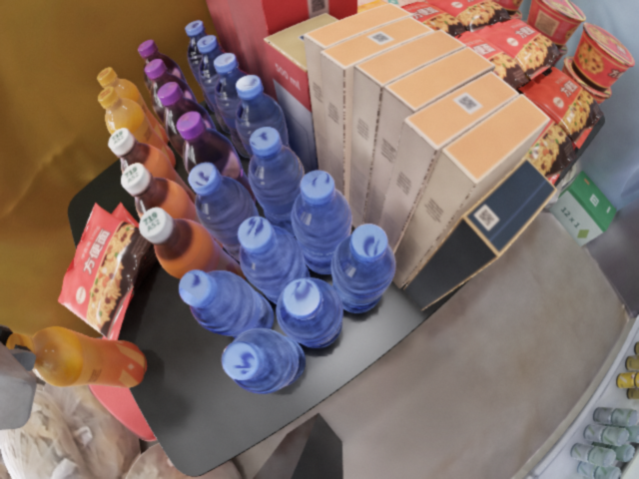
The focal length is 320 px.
Of the long carton seen at [407, 29] and the water bottle seen at [239, 312], which lies nearer to the camera? -> long carton
How far into the scene is the noodle packet seen at [95, 294], counting from the camera? (in cm) Round it. -> 40
Please compare the juice bottle seen at [119, 360] and point [381, 134] and say which is nearer to the camera. -> point [381, 134]
